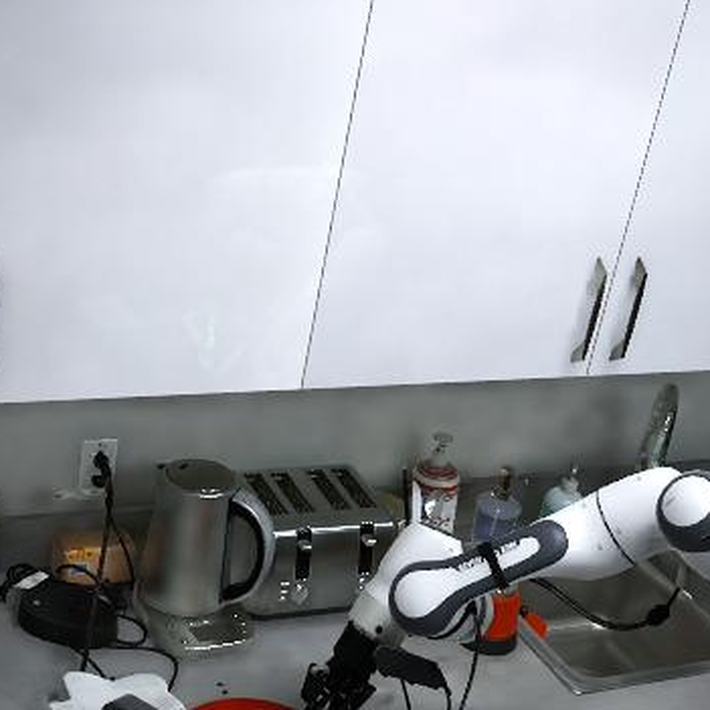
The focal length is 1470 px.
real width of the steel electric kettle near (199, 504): 0.7 feet
